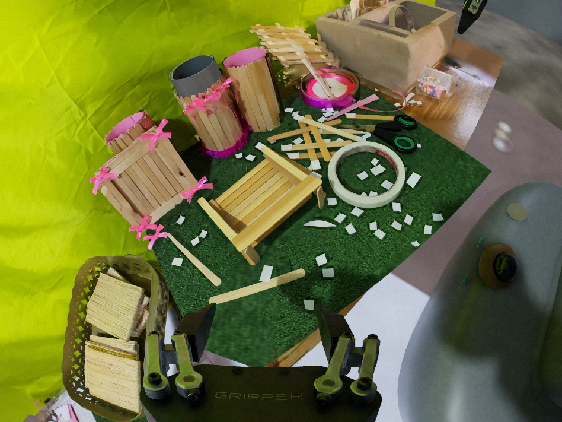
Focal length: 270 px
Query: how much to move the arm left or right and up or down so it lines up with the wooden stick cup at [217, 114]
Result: Left by 0.07 m / up by 0.18 m
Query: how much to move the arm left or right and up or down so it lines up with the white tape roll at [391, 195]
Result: Right by 0.14 m / up by 0.08 m
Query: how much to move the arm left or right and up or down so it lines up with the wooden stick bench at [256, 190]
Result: Left by 0.01 m / up by 0.08 m
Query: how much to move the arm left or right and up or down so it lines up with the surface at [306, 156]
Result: Right by 0.05 m / up by 0.13 m
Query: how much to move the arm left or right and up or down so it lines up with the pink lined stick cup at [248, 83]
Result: Left by 0.03 m / up by 0.22 m
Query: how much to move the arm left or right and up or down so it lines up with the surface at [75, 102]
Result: Left by 0.25 m / up by 0.20 m
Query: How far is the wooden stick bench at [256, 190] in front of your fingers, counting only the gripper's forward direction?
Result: About 0.15 m
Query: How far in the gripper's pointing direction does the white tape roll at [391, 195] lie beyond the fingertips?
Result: About 0.09 m
